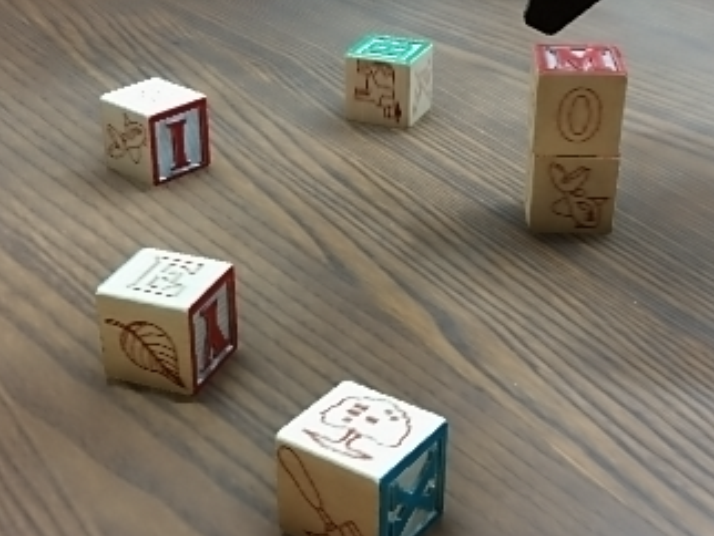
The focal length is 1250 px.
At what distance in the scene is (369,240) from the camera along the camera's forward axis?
1.470 ft

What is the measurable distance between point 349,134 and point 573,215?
125 mm

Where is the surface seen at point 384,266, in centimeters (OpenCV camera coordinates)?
(0.9, 0.0, 43.0)

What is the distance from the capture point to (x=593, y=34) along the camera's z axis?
0.66 meters

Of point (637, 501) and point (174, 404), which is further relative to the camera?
point (174, 404)

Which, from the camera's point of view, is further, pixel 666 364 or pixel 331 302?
pixel 331 302

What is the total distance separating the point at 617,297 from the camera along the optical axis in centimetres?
41.2

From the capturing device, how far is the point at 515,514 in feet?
1.03

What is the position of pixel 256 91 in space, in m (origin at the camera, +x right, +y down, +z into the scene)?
(-0.047, -0.081, 0.581)

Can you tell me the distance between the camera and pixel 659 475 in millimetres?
328

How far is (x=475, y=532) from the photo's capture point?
1.007ft

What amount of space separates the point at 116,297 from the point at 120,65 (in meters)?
0.29

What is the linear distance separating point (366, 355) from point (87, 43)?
331 millimetres

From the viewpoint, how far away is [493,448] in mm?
338

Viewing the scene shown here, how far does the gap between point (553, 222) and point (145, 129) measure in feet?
0.52

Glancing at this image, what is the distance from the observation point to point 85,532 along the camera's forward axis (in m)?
0.31

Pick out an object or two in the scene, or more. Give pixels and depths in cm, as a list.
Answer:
- block (187,322): 34.6 cm

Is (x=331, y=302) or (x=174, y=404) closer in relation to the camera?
(x=174, y=404)
